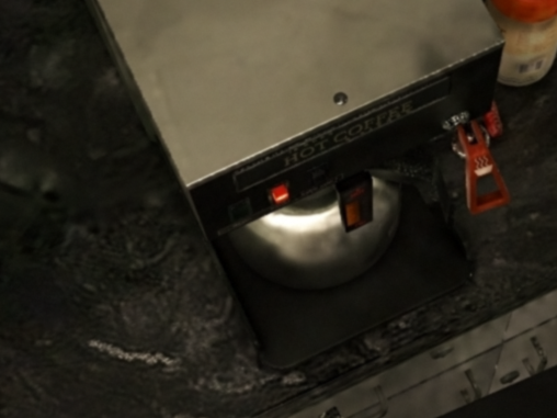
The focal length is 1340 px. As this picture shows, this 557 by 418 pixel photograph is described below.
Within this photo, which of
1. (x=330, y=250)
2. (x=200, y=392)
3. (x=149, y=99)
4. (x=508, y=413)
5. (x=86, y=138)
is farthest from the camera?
(x=86, y=138)

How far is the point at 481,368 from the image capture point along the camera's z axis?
1.491m

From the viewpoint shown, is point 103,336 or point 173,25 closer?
point 173,25

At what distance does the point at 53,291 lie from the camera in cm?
126.6

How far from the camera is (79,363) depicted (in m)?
1.239

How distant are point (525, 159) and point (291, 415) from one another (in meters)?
0.328

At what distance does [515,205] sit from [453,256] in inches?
3.20

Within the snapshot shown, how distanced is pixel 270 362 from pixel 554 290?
280 millimetres

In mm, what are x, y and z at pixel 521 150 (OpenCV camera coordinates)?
(232, -55, 1275)

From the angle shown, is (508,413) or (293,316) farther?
(293,316)

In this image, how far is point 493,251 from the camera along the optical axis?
1.244m

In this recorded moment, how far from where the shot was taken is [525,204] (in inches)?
49.48

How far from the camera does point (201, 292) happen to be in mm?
1253

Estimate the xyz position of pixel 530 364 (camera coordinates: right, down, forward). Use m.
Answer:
(0.293, 0.182, 1.558)

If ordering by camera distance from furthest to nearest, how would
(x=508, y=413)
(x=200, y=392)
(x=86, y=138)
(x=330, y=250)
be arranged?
(x=86, y=138)
(x=200, y=392)
(x=330, y=250)
(x=508, y=413)

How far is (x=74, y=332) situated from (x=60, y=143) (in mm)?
194

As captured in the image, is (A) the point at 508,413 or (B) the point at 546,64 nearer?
(A) the point at 508,413

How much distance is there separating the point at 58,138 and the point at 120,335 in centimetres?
21.2

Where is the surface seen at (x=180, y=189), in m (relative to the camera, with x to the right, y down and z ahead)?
(-0.093, -0.019, 1.260)

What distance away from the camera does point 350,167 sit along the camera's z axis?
0.901 meters

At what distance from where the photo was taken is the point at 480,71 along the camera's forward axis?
85.2 cm

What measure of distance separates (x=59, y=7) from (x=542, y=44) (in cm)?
49.3

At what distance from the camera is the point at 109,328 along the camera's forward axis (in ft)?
4.096
